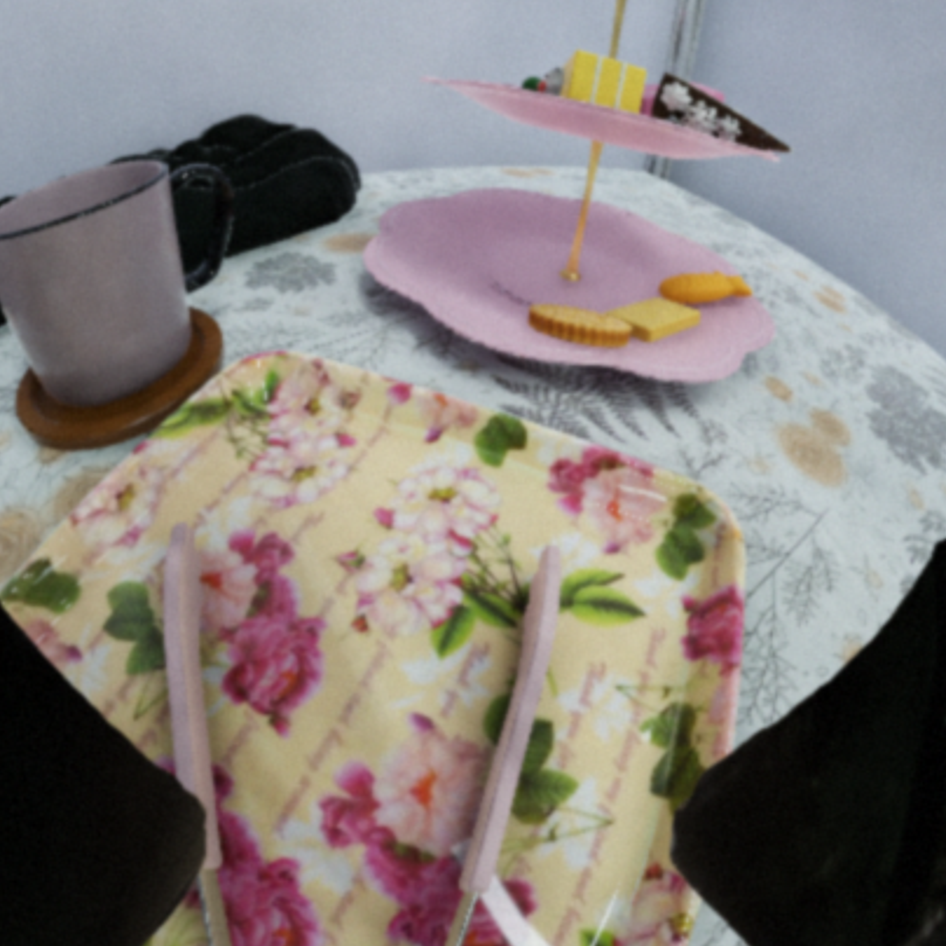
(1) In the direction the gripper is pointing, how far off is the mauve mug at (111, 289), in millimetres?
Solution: 80 millimetres.
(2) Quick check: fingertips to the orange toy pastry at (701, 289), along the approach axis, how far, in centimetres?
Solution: 18.1 centimetres.
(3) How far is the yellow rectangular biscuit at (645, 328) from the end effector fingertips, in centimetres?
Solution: 24.4 centimetres.
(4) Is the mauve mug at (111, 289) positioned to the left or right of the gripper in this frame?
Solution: Left.
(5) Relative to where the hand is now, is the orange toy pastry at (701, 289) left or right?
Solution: Right.
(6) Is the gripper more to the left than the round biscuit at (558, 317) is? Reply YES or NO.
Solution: YES.
